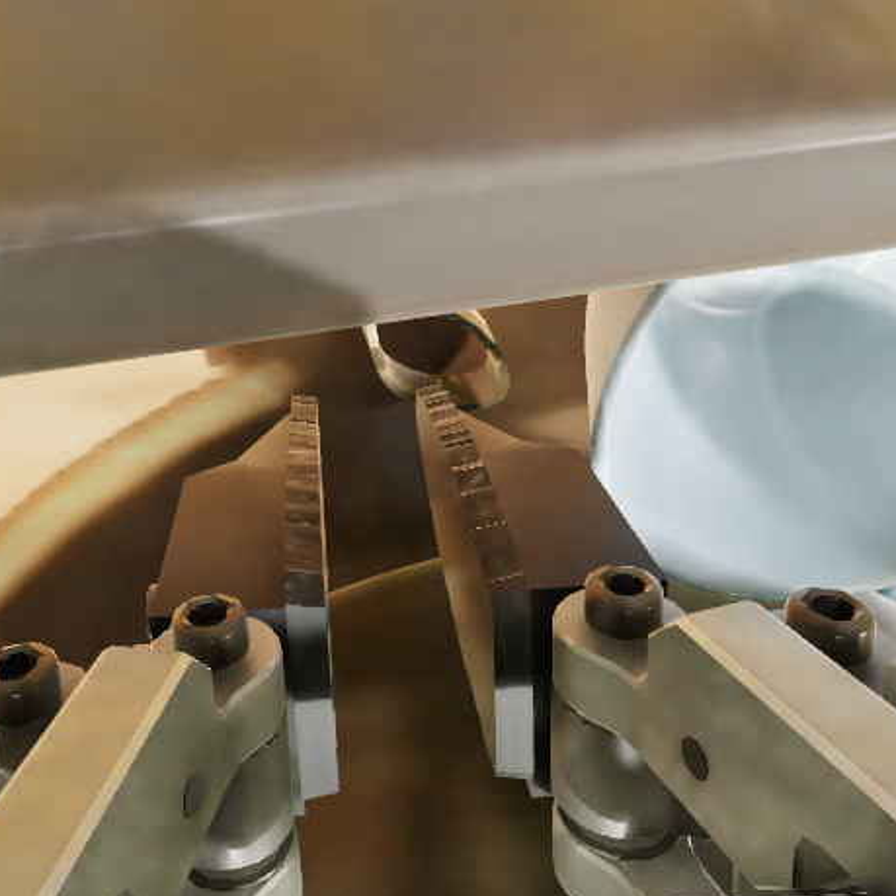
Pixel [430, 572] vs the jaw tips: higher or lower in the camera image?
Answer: Lower.
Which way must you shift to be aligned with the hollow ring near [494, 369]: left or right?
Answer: Right.
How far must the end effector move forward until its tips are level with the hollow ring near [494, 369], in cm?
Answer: 1.0 cm.
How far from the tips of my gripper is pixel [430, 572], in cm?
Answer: 3.1 cm.
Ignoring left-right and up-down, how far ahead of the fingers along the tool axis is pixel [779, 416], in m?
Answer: 0.010 m.
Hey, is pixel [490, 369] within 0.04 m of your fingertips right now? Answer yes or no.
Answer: Yes.
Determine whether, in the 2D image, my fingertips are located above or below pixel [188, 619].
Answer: Above.
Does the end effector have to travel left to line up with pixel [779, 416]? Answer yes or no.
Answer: No.
